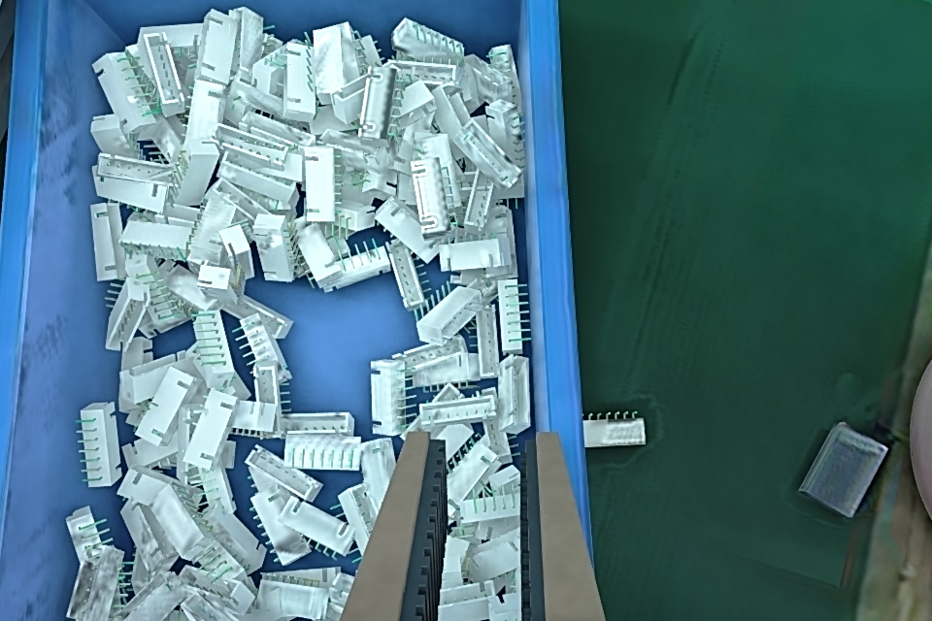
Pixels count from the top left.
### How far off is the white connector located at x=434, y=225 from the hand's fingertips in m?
0.077 m

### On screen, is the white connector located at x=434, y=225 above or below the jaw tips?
Above

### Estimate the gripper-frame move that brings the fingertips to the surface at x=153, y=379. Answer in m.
Left 0.089 m, then down 0.010 m, then forward 0.063 m

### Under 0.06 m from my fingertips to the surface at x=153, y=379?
No

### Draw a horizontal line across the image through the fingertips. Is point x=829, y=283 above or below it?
Above

